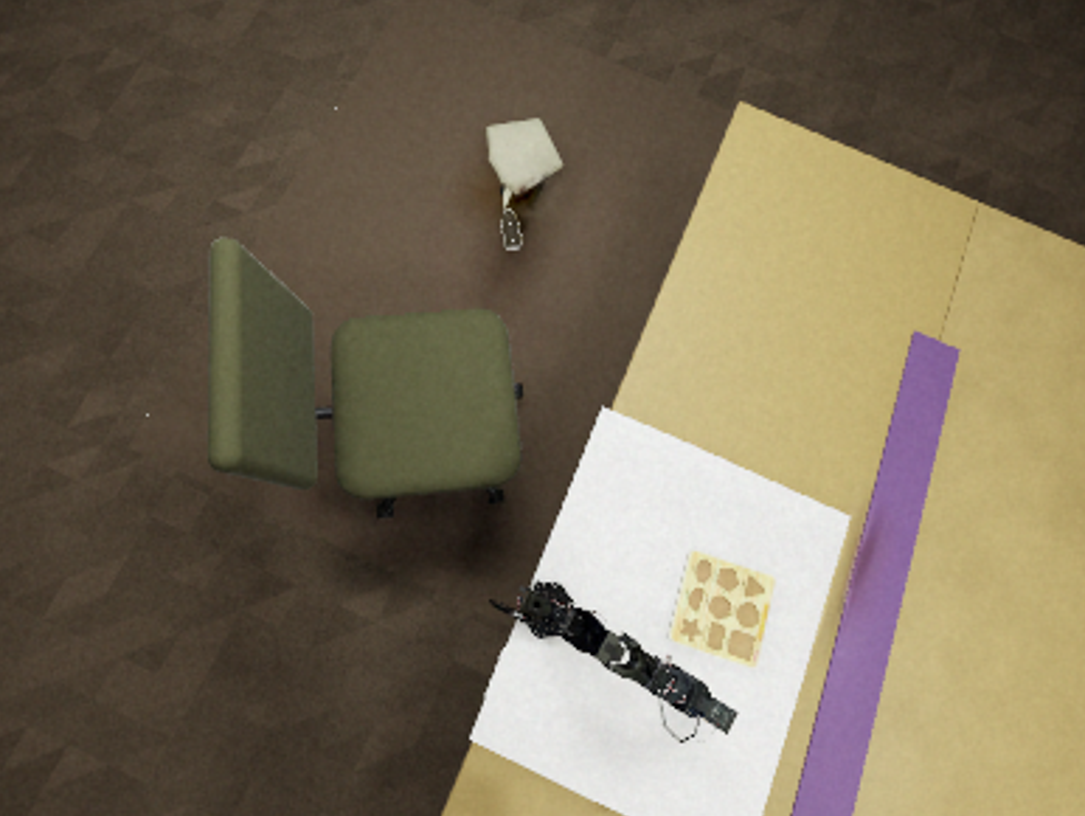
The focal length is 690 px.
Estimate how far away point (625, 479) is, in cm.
143.1
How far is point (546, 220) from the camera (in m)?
2.408
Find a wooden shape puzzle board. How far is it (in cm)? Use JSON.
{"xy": [726, 623], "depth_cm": 135.6}
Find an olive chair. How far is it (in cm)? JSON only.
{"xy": [442, 400], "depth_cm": 173.4}
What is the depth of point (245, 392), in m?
1.229
